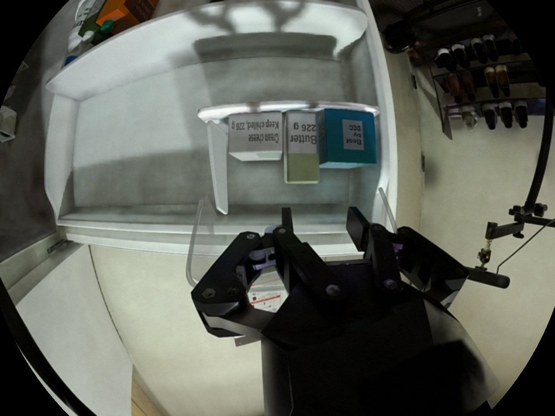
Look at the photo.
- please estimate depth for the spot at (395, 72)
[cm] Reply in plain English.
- Estimated at 96.1 cm.
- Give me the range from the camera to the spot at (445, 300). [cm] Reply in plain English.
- It's 7.0 cm away.
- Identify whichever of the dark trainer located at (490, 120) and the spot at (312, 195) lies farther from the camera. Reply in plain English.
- The more distant is the dark trainer located at (490, 120).
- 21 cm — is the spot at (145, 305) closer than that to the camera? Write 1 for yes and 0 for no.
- 0
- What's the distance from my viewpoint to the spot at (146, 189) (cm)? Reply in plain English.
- 29.7 cm from the camera.
